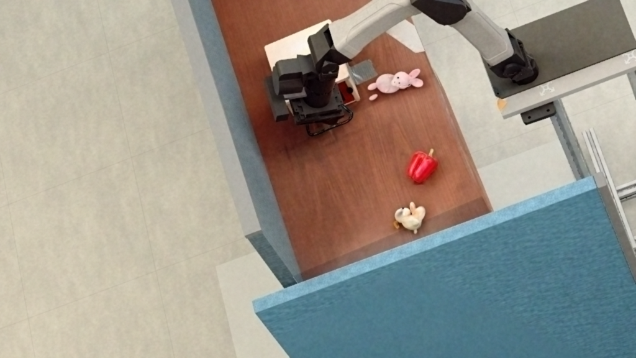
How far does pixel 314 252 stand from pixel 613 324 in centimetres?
69.0

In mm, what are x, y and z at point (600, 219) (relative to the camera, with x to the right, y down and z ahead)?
(548, 79, 4014)

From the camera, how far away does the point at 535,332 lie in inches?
170.91

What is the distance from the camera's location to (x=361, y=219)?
13.678 feet

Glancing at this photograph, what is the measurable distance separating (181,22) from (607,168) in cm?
120.2

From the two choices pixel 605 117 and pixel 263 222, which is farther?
pixel 605 117

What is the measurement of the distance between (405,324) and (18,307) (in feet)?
4.62

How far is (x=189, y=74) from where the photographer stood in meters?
5.42

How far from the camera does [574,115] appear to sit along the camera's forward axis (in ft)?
16.43

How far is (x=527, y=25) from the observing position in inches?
166.90

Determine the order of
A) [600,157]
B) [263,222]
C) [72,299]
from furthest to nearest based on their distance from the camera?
[72,299] → [600,157] → [263,222]

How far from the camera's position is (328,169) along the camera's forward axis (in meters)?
4.25

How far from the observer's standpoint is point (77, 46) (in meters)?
5.58

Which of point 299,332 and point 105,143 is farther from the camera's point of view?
point 105,143

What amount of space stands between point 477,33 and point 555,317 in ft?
2.19

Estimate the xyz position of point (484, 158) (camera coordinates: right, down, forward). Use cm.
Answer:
(40.4, -5.0, 502.7)

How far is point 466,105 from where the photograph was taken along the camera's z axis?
5115mm
